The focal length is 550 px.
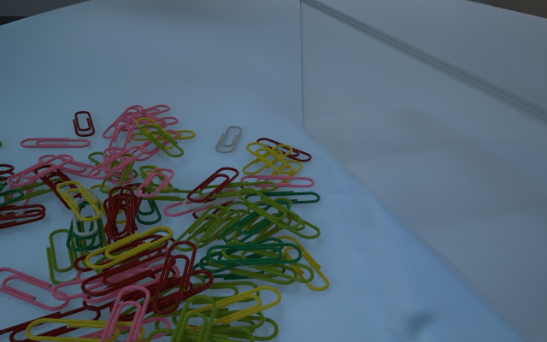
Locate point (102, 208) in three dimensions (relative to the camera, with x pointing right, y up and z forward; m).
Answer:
(-0.059, -0.013, 0.192)

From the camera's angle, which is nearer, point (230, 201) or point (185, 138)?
point (230, 201)

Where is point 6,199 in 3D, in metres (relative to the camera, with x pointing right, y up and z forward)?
(-0.092, -0.010, 0.190)

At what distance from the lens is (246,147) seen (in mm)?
234

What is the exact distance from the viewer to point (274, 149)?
238mm

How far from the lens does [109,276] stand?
151 mm

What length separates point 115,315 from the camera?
0.446ft

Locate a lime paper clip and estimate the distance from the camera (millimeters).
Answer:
(182, 328), 133 millimeters

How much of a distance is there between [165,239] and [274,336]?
0.046 m

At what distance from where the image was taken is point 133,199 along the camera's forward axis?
0.185 m

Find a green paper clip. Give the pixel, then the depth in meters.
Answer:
[247,248], 0.163 meters

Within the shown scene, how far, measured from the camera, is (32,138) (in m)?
0.237

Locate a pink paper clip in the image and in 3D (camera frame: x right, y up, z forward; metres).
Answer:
[125,113], at (-0.069, 0.027, 0.258)

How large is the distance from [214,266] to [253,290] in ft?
0.057

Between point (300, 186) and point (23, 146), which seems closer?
point (300, 186)

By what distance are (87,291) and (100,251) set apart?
0.018 m

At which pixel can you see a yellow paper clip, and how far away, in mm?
[238, 297], 150 mm

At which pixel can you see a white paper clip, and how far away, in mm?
[220, 143], 243 mm

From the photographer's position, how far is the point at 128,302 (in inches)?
5.54

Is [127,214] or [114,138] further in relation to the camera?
[114,138]

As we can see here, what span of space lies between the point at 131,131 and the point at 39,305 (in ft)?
0.356

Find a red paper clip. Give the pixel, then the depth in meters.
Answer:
[179,243], 0.162 meters

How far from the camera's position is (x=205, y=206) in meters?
0.193
